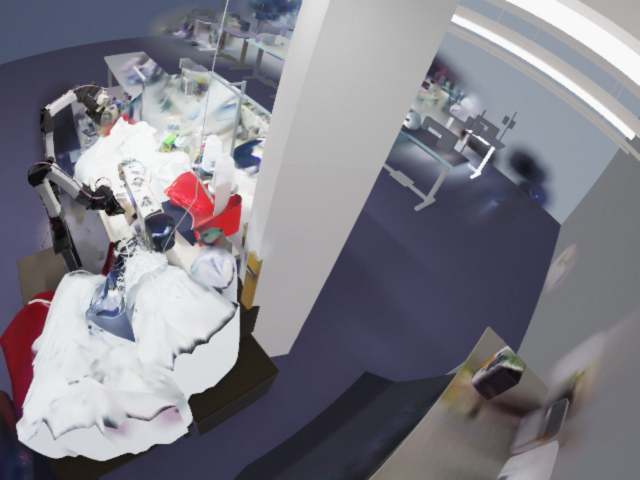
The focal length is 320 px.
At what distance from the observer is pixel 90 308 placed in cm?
107.3

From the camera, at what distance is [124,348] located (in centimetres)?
103.4

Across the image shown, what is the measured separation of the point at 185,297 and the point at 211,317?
0.135 meters

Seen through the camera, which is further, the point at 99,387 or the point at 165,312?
the point at 165,312

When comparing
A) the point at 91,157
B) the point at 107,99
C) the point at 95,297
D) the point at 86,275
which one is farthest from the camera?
the point at 91,157

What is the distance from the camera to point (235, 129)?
4.094ft

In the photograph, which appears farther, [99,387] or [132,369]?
[132,369]

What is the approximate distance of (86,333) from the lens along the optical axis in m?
1.019

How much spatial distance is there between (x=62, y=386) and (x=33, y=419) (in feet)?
0.659

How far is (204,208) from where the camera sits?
4.742 feet

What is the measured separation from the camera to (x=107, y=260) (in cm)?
131.0

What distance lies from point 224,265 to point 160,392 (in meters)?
0.546

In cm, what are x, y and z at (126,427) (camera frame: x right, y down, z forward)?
(-63.2, 61.3, 78.0)

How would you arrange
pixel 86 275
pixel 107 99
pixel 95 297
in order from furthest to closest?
1. pixel 107 99
2. pixel 86 275
3. pixel 95 297

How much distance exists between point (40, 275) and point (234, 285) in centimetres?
126.3

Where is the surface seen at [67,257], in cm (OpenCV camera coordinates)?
(-131.1, 9.1, 129.0)

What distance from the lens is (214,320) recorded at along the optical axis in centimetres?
111.3

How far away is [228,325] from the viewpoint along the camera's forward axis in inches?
44.69

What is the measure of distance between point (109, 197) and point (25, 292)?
2.785 ft

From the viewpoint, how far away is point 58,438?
1.962 feet

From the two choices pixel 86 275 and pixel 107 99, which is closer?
pixel 86 275

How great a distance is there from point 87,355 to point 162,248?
0.555 m

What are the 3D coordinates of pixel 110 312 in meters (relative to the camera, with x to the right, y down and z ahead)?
(-0.854, 0.295, 1.082)
